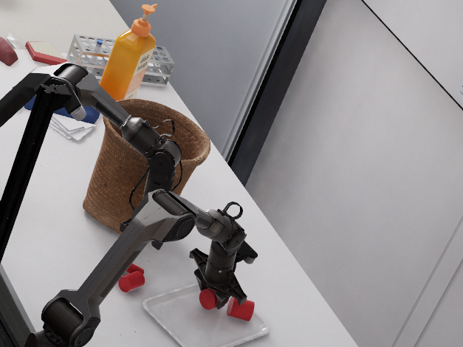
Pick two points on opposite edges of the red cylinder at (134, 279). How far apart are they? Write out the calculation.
Real span ≈ 5.9 cm
Edges: (119, 286), (143, 276)
Span in the image = sqrt((143 - 119)^2 + (286 - 276)^2) = 26 px
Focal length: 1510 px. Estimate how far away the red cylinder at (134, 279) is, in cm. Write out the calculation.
Depth = focal length * real span / span in the image = 1510 * 5.9 / 26 = 342.7 cm
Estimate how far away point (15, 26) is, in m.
4.101
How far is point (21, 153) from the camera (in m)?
2.935
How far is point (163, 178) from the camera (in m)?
3.151
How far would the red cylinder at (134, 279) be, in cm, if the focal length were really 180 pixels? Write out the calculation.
Depth = focal length * real span / span in the image = 180 * 5.9 / 26 = 40.8 cm
